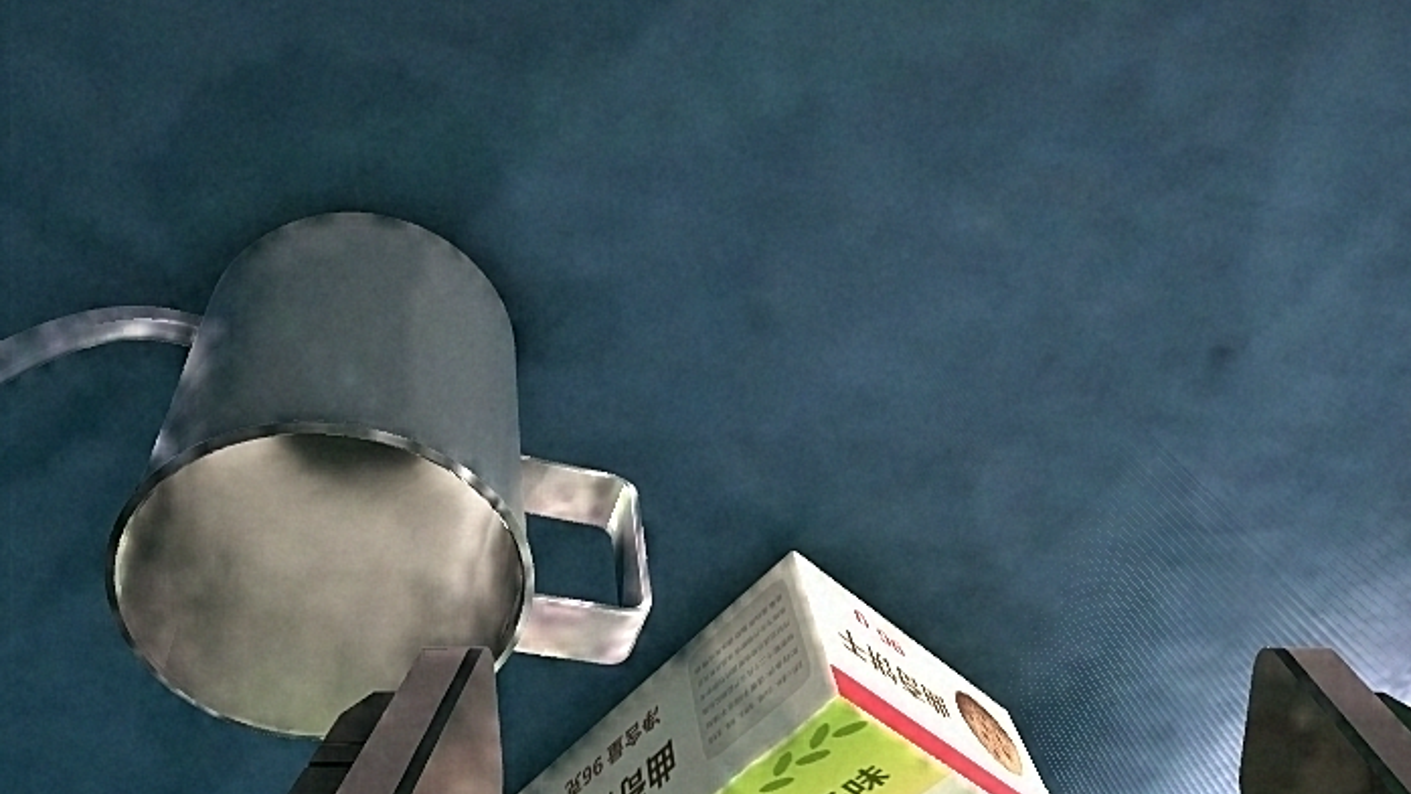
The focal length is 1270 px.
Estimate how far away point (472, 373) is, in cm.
22.6
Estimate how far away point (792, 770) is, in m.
0.30
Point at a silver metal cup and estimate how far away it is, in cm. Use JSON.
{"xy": [288, 444], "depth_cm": 28.2}
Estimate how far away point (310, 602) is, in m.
0.25
